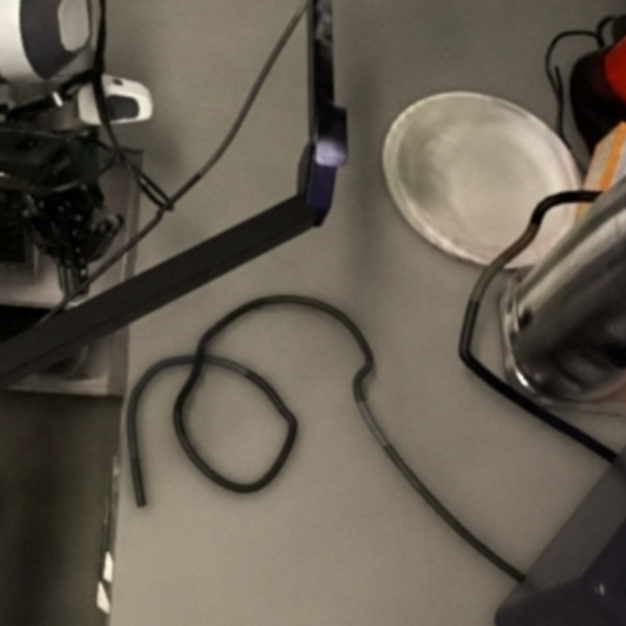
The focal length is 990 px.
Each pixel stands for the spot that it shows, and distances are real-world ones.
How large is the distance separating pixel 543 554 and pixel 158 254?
471 millimetres

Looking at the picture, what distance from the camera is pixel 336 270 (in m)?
1.040

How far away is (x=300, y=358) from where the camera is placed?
0.986m

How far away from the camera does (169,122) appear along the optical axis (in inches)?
42.17

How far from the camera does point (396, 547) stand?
3.037 feet

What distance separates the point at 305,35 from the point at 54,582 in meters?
1.061

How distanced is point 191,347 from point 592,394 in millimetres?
402

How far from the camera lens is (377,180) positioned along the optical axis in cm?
110.3

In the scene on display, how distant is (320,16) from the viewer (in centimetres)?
78.3

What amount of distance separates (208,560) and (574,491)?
0.374 meters

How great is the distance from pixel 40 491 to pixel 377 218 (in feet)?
3.237

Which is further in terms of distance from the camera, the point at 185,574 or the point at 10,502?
the point at 10,502

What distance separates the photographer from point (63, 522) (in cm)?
175.3

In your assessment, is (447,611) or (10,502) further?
(10,502)

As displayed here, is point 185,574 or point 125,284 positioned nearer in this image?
point 125,284

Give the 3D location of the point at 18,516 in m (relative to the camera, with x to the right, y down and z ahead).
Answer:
(-0.529, 0.365, 1.738)

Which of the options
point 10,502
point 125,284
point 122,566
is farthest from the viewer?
point 10,502

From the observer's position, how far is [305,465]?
938mm

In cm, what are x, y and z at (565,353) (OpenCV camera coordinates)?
(23.9, 3.9, 95.5)

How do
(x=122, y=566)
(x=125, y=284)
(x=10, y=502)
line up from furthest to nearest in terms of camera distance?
(x=10, y=502), (x=122, y=566), (x=125, y=284)

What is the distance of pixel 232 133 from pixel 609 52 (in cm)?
60.8

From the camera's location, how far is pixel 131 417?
908 millimetres

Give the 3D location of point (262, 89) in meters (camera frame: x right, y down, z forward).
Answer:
(-0.058, -0.254, 1.121)
